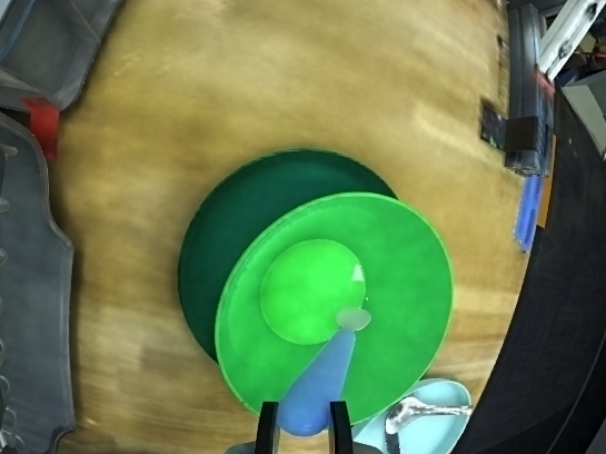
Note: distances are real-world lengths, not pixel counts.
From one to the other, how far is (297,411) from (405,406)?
0.783 feet

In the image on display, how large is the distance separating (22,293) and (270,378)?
0.19 m

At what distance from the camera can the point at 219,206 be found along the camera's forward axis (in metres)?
0.21

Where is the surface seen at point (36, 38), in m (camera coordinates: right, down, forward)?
(-0.146, -0.100, 0.103)

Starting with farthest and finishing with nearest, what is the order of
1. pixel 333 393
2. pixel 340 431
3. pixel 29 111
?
1. pixel 29 111
2. pixel 333 393
3. pixel 340 431

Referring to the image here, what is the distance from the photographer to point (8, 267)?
149mm

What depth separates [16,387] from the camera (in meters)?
0.15

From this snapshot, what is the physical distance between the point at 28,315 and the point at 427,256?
290mm

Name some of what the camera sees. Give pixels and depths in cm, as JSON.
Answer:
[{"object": "silver spoon", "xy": [396, 413], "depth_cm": 27.8}]

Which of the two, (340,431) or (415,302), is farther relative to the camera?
(415,302)

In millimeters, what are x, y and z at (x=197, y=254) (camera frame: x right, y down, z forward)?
(-74, 19, 211)

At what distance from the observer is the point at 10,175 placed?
143 mm

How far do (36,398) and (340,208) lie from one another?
0.938 feet

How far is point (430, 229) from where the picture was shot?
0.599 feet

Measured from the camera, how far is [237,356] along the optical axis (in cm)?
17.5

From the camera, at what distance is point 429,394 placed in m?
0.30

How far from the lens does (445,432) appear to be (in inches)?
12.89
